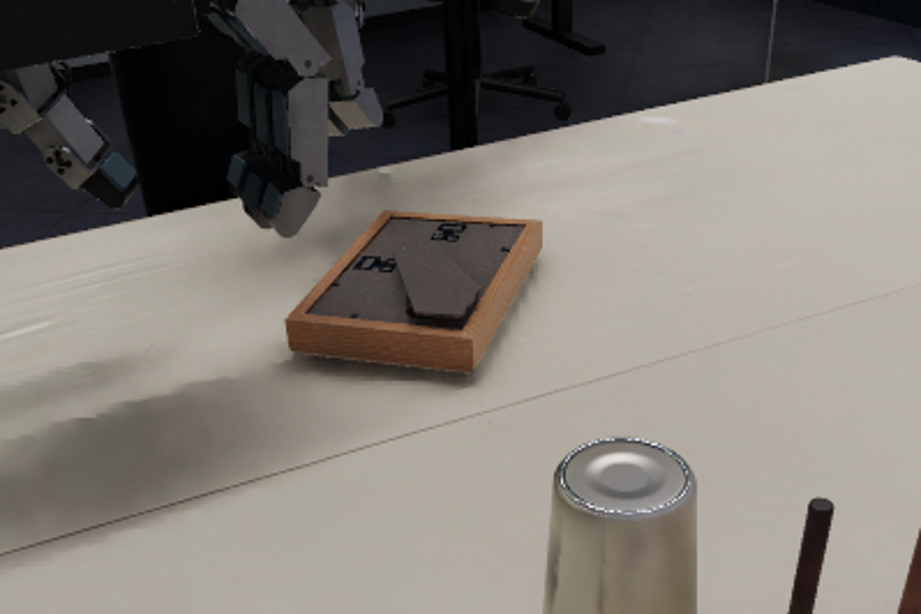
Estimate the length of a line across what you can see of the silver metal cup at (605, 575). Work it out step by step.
Physical span ≈ 5.1 cm
Opposite edges: (544, 575), (696, 575)
Span in pixels = 696 - 544 = 152 px
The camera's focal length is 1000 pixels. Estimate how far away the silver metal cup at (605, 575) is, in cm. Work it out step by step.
Distance = focal length * physical span / span in pixels = 1000 * 5.1 / 152 = 33.6 cm
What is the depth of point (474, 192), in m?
0.83
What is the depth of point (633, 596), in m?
0.33
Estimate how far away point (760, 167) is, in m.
0.83
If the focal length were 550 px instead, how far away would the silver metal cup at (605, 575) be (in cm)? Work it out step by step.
Distance = focal length * physical span / span in pixels = 550 * 5.1 / 152 = 18.5 cm
